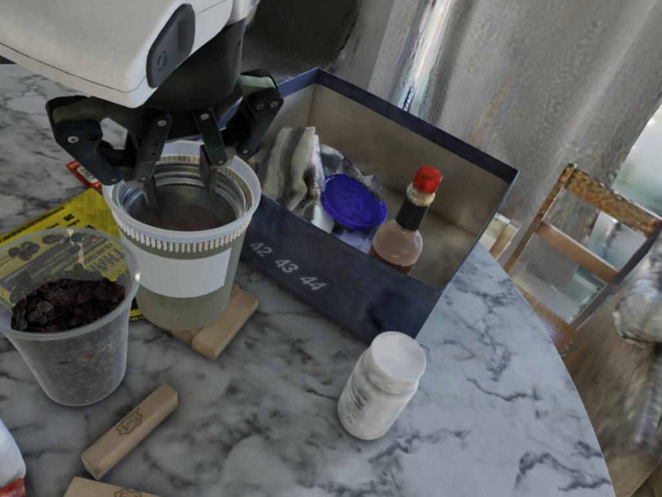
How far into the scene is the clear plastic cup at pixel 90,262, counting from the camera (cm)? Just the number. 32.2
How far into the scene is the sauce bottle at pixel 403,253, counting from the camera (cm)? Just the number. 43.7
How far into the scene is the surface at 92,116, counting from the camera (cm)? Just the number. 26.0
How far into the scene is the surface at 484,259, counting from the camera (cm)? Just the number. 62.0
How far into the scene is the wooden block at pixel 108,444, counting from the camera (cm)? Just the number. 33.3
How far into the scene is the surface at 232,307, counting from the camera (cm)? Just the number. 45.4
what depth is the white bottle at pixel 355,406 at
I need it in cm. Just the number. 38.0
